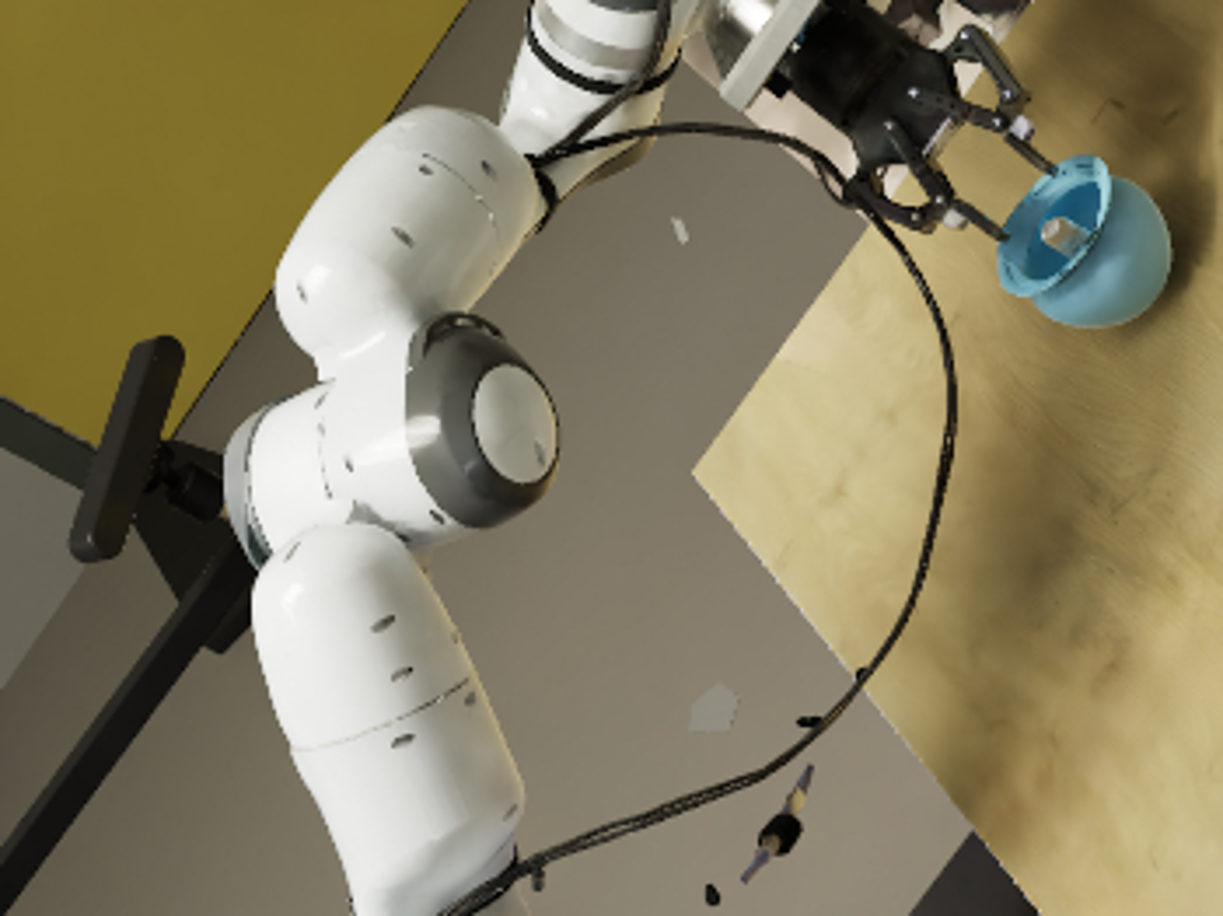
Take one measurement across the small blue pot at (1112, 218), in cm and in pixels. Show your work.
True size ≈ 9.9 cm
Edge pixels: (1044, 314), (1132, 182)
Size in pixels = √((1132 - 1044)² + (314 - 182)²) = 159 px
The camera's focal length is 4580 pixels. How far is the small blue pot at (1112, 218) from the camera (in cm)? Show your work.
Distance = focal length × true size / size in pixels = 4580 × 9.9 / 159 = 285.2 cm
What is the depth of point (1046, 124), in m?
3.091
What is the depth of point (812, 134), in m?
3.747
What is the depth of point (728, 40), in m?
2.903
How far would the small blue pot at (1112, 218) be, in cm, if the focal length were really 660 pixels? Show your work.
Distance = focal length × true size / size in pixels = 660 × 9.9 / 159 = 41.1 cm
